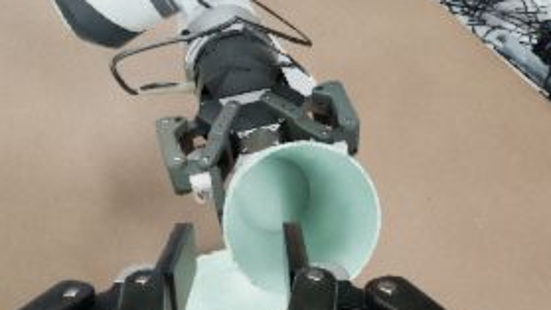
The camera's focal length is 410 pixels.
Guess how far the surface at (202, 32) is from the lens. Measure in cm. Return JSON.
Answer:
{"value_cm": 34.4}
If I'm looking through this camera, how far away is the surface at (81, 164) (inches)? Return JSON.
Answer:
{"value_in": 20.8}
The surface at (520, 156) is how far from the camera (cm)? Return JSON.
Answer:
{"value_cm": 61.1}
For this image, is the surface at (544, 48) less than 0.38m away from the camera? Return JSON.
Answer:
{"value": false}
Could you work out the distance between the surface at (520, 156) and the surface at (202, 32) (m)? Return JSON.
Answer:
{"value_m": 0.501}
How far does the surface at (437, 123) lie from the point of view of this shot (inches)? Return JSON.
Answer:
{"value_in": 24.9}
